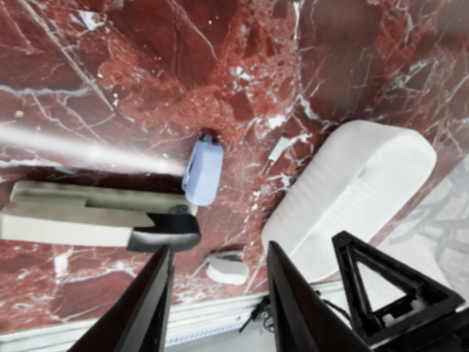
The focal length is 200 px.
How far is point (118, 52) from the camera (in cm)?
14.1
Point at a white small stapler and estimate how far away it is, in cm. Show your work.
Pixel: (217, 267)
Endpoints: (206, 271), (247, 266)
Apparent size = sqrt((247 - 206)**2 + (271 - 266)**2) = 41 px
Actual size ~ 6.0 cm
Distance from the camera = focal length * actual size / apparent size = 200 * 6.0 / 41 = 29.3 cm
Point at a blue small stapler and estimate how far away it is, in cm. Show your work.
Pixel: (209, 169)
Endpoints: (194, 204), (211, 137)
Apparent size = sqrt((211 - 194)**2 + (204 - 137)**2) = 69 px
Actual size ~ 6.5 cm
Distance from the camera = focal length * actual size / apparent size = 200 * 6.5 / 69 = 18.8 cm
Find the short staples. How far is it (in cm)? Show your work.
Pixel: (278, 147)
Endpoints: (270, 159), (284, 137)
Apparent size = sqrt((284 - 270)**2 + (159 - 137)**2) = 26 px
Actual size ~ 2.9 cm
Distance from the camera = focal length * actual size / apparent size = 200 * 2.9 / 26 = 22.3 cm
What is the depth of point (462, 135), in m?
0.409
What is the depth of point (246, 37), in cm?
16.6
